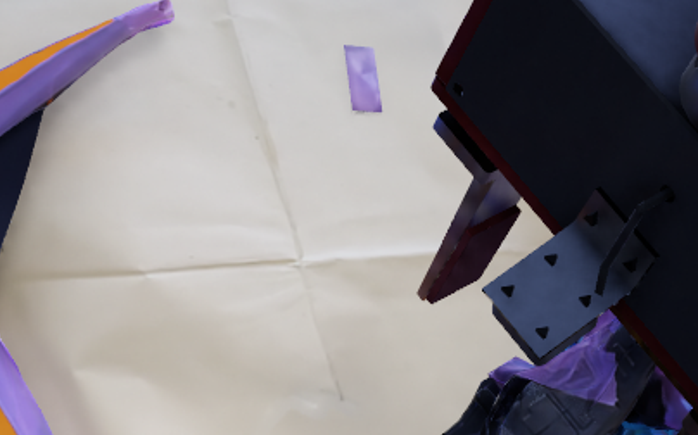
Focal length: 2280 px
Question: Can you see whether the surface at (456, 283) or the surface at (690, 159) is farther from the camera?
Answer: the surface at (456, 283)

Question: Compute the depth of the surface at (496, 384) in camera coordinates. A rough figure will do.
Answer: 31 inches

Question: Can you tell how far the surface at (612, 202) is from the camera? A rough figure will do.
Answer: 26 inches

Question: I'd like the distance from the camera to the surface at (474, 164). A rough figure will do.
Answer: 28 inches

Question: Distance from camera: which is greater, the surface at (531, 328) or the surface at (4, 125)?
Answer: the surface at (4, 125)

